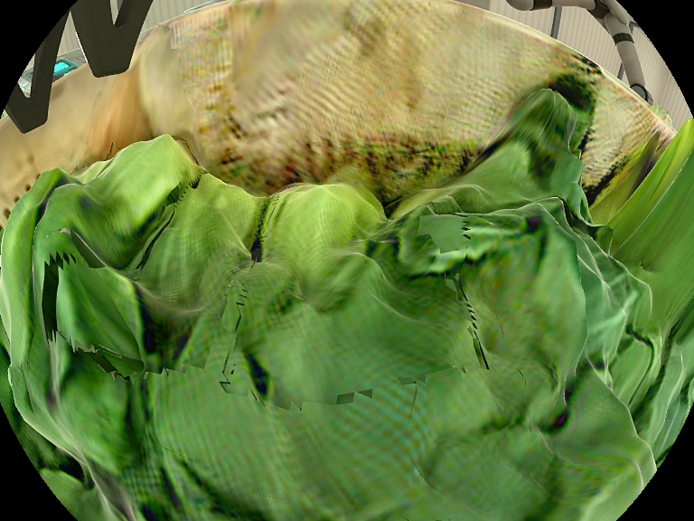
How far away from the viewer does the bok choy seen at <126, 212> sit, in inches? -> 3.1 inches
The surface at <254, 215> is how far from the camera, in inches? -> 5.0 inches
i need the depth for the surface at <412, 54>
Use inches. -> 3.5 inches
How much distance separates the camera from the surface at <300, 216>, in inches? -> 4.1 inches
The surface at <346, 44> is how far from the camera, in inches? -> 3.5 inches
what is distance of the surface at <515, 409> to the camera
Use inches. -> 1.6 inches
